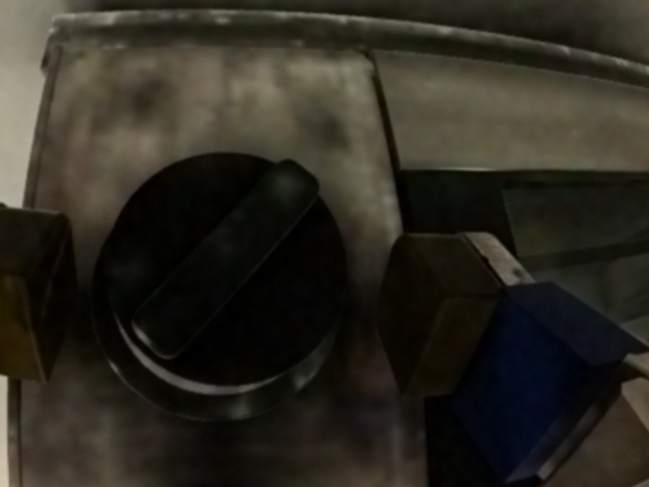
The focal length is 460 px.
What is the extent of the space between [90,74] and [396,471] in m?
0.095

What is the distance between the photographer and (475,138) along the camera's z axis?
0.095m

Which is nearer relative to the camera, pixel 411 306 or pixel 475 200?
pixel 411 306

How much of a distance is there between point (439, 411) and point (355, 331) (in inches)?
0.83

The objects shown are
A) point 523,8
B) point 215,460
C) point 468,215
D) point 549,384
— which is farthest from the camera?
point 523,8

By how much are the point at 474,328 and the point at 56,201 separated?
7.0cm

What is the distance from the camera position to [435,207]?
0.088 meters

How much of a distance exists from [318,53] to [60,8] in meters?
0.066

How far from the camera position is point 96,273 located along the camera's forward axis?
6.8cm

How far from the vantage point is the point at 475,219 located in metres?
0.089

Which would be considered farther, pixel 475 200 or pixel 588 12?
pixel 588 12

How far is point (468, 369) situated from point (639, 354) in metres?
0.022

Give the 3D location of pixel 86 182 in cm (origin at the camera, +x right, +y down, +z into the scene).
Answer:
(-4.2, -1.0, 7.3)

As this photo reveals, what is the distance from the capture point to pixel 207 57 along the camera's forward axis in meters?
0.087

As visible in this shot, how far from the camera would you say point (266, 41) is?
92mm

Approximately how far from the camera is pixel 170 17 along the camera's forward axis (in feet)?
0.289

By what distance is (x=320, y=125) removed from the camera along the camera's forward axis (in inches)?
3.48

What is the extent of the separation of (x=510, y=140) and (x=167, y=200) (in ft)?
0.252

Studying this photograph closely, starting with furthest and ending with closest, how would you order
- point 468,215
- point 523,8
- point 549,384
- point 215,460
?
point 523,8
point 468,215
point 215,460
point 549,384

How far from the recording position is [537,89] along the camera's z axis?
10.6cm

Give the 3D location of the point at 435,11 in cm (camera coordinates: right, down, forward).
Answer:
(3.3, -6.2, 11.2)

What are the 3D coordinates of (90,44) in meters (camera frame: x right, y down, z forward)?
(-0.049, -0.042, 0.082)
